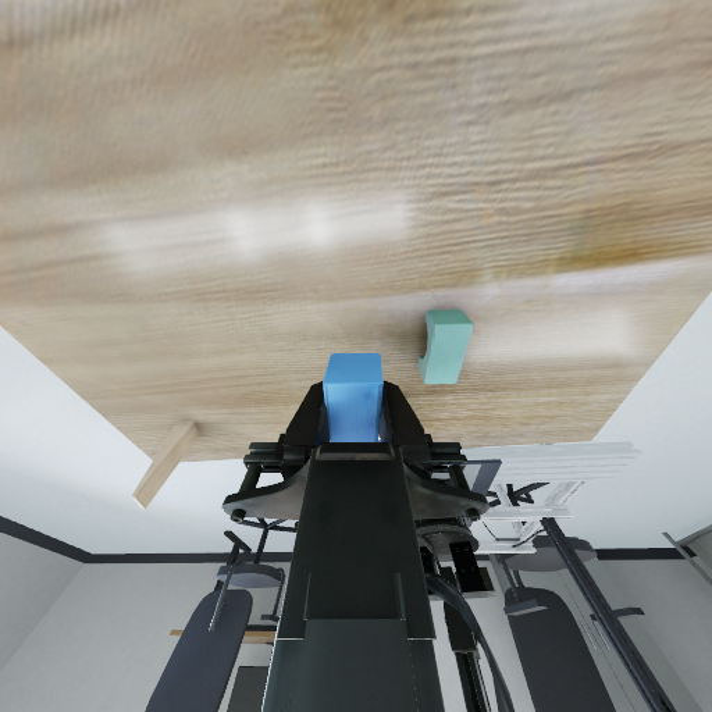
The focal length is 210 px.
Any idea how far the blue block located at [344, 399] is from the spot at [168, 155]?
approx. 19.1 cm
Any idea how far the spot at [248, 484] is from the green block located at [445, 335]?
approx. 15.9 cm
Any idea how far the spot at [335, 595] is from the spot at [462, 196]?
approx. 20.2 cm
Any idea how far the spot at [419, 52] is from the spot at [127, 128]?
approx. 17.5 cm
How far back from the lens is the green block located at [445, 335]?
approx. 17.1 cm
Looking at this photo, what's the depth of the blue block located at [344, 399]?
approx. 10.9 cm
